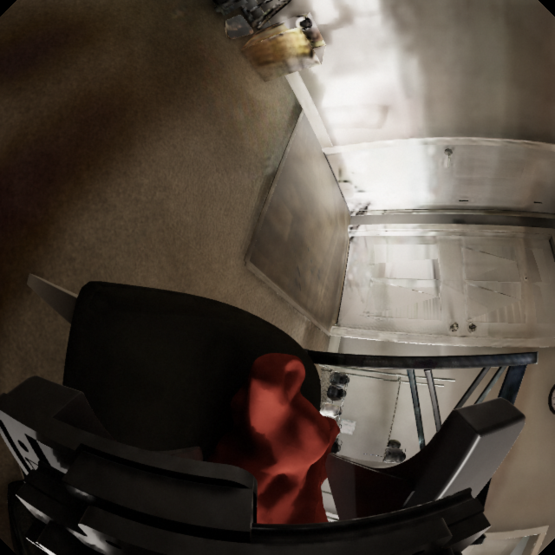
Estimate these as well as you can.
Question: Ranking the spot at <277, 469> and the shoe rack at <401, 375> by distance from the camera, which comes out farther? Answer in a sentence.
Answer: The shoe rack at <401, 375> is the farther one.

Question: Please tell me the depth of the spot at <199, 312> as seen from the camera. Answer in a sentence.
Answer: I'd estimate 19.9 centimeters.

Question: Is the spot at <287, 468> less than 30 centimeters from the camera? (yes/no)
Answer: yes

Question: The spot at <455, 479> is how far from the camera? Answer in a sentence.
Answer: The depth is 3.7 centimeters.

Question: How do the spot at <190, 205> and the spot at <53, 343> compare, which is closer to the camera? Tell me briefly.
Answer: Should be the spot at <53, 343>.

